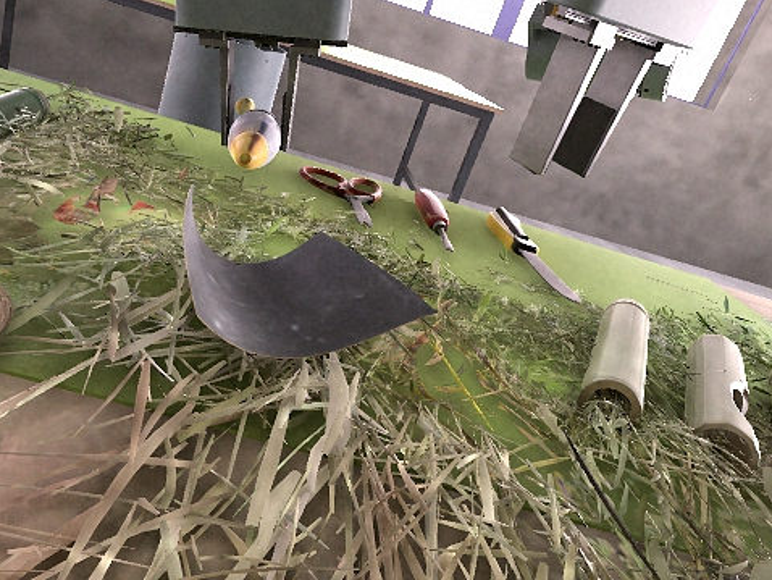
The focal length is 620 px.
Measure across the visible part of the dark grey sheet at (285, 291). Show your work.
Actual span ≈ 10.8 cm
Edge pixels: (184, 255), (390, 330)
Apparent span = √((390 − 184)² + (330 − 255)²) = 219 px
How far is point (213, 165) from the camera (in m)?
0.600
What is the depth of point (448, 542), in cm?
24.2
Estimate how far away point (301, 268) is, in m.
0.378
